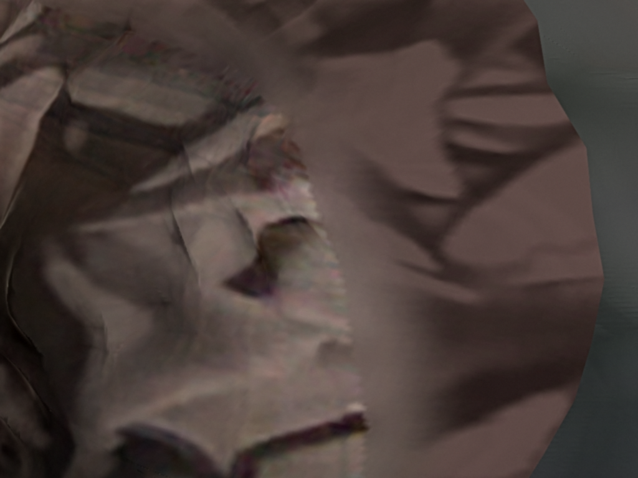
* **pixel (227, 323) / pixel (387, 213) distance (centimetres):** 6.8
* **depth reading for pixel (83, 450) (centimetres):** 43.8
* **depth of pixel (227, 323) (centimetres):** 46.3
